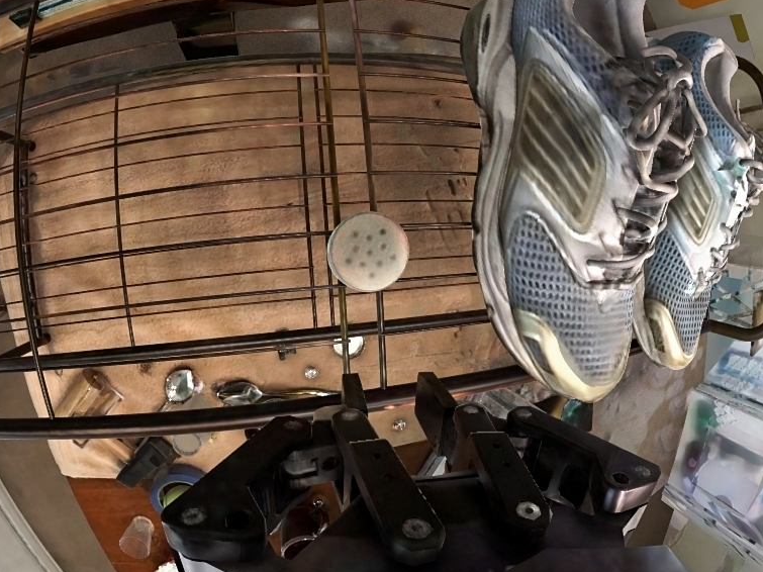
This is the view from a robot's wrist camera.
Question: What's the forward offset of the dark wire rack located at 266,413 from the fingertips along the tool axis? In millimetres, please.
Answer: around 33 millimetres

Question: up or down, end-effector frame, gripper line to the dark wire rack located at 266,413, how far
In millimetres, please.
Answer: 27 millimetres down

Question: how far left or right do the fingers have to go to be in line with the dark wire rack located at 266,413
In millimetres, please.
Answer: 59 millimetres left

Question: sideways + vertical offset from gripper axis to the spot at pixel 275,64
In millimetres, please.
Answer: 71 millimetres left and 243 millimetres up

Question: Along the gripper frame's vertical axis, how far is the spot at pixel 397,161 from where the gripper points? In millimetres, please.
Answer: 166 millimetres up

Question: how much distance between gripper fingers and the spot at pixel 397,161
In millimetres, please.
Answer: around 425 millimetres

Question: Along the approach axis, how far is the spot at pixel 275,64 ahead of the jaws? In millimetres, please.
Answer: around 225 millimetres

